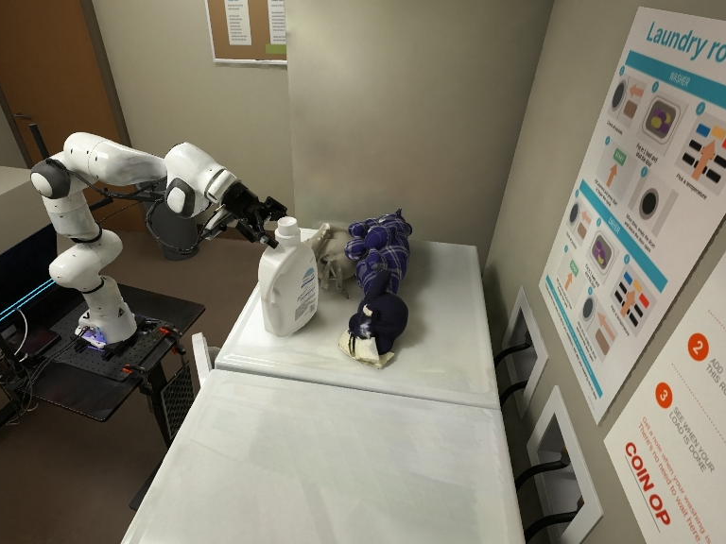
Let me know the depth of the white laundry detergent jug located at <291, 285>. (Unit: cm) Digits only.
102.7

How far is the blue plaid cloth located at <392, 229> from me, looking through this camera? (Unit: cm) Digits only.
126.9

Is the navy cloth located at <383, 321> out past 200 centimeters from the camera?
no

What is the true 3D distance from the blue plaid cloth located at <392, 229> to the white laundry detergent jug located at <291, 285>? (Unit: cm) Digits only.
38.7

What's the length of the vector from the spot at pixel <193, 173> to the navy cloth located at <383, 321>? (Unit: cm) Digits only.
57.1

What's the z-distance of the spot at pixel <35, 135> from the camera? (Unit: cm) Digits only.
140.7

Is the spot at pixel <560, 47> at less than 140 centimeters from the camera?
yes

